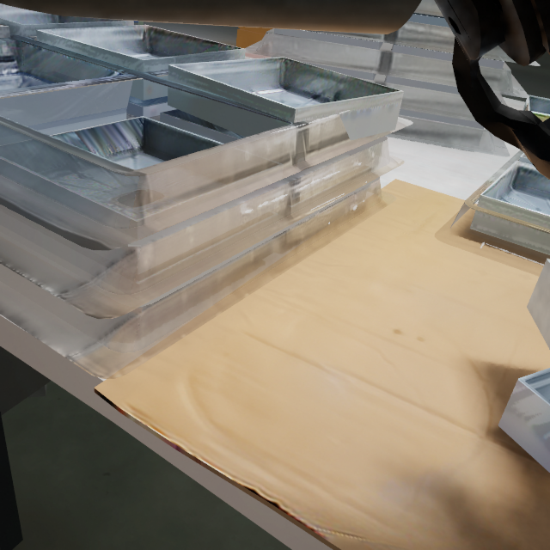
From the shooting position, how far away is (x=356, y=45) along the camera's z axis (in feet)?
2.275

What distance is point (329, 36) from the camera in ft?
2.281

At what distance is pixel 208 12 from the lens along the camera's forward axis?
8.5 centimetres

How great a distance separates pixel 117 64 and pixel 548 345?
0.373m

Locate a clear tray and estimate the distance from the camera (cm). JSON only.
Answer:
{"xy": [444, 71], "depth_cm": 67.5}

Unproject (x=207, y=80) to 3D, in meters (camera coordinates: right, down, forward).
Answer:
(-0.048, -0.140, 0.407)

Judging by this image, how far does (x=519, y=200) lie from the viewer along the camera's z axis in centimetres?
53.9

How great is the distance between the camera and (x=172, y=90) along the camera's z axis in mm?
437

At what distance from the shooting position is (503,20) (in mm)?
122

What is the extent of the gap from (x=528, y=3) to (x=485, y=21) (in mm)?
14

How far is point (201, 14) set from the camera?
0.280ft

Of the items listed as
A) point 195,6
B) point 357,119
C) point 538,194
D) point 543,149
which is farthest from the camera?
point 538,194

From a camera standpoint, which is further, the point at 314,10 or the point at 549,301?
the point at 549,301

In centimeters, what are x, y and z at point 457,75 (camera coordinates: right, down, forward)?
(4.7, -5.2, 14.7)

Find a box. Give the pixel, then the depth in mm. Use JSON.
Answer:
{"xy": [269, 76], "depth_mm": 513}

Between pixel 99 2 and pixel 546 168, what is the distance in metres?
0.109

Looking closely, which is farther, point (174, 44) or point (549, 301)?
point (174, 44)

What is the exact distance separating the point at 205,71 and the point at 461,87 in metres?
0.347

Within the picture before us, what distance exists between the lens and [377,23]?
0.295ft
